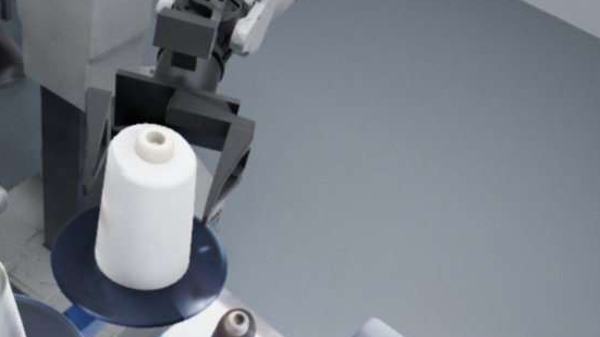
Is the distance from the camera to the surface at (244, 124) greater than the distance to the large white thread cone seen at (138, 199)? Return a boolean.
true
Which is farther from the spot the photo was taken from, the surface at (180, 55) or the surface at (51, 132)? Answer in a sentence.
The surface at (51, 132) lies farther out.
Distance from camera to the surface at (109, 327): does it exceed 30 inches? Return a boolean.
true
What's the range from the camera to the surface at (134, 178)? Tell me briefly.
Estimated at 16.5 inches.
